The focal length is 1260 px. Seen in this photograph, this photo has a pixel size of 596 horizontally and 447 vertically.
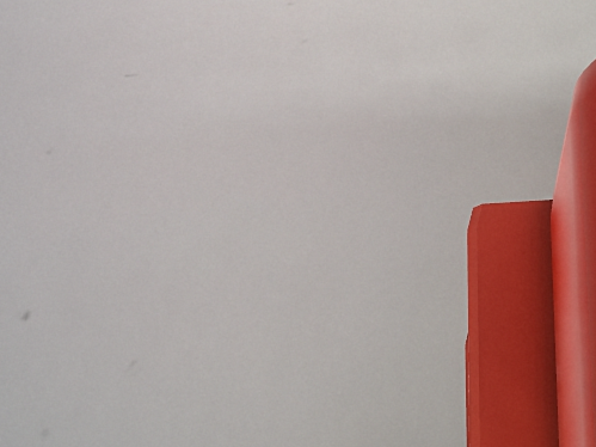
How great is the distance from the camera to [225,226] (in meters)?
0.268

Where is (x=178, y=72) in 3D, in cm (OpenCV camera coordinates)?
(-2.8, -3.6, 29.8)

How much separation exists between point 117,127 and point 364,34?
2.42 inches

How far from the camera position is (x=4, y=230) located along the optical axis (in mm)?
278

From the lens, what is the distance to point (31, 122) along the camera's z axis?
29.6 centimetres

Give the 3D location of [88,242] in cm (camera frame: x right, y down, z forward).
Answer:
(-4.5, 0.4, 27.2)

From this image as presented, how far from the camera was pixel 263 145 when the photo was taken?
0.280 m

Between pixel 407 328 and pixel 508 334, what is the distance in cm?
19.7

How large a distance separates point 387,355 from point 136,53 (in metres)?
0.106

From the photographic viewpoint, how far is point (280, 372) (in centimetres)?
24.5

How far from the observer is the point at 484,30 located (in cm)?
29.0

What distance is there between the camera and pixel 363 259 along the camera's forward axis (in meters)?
0.257

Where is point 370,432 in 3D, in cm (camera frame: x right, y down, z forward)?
(1.4, 3.9, 23.4)

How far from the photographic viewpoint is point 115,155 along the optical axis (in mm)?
286

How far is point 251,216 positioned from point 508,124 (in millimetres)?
59

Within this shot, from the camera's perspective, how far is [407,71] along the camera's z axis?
0.287 metres
